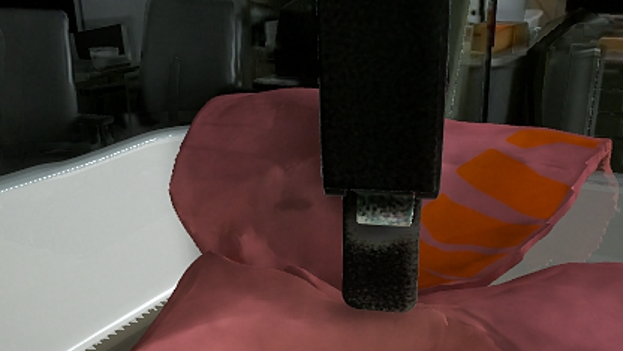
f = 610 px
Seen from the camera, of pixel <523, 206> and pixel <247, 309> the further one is pixel <523, 206>.
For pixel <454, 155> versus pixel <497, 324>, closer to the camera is pixel <497, 324>.
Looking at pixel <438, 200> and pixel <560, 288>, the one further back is pixel <438, 200>.
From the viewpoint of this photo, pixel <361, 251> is 17.5 cm away.
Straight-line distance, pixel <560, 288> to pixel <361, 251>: 6.7 cm.
